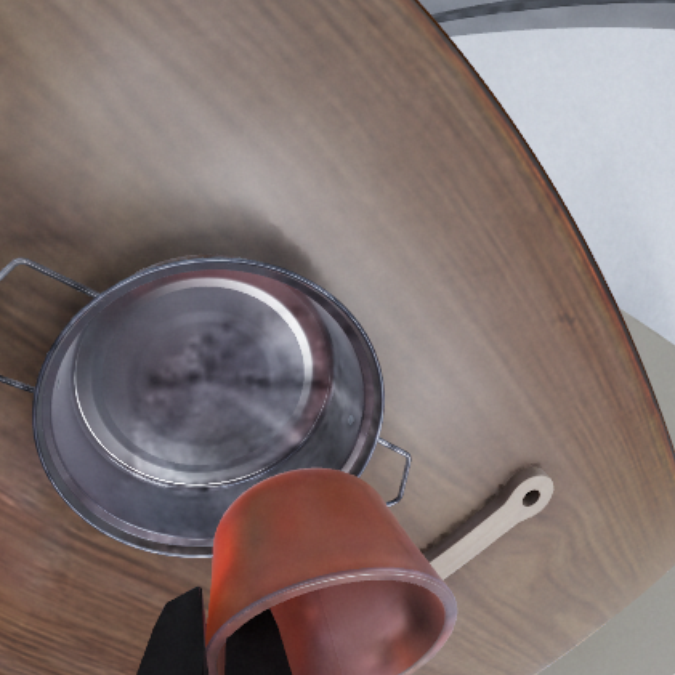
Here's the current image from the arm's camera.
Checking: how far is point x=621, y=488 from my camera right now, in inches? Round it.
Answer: 11
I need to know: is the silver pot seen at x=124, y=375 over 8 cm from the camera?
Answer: Yes
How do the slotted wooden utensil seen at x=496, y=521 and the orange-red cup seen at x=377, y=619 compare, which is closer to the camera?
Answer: orange-red cup
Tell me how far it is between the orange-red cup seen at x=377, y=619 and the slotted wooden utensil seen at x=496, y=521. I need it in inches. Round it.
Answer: 5
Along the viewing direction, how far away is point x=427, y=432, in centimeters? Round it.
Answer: 21
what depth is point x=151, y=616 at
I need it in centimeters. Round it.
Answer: 21
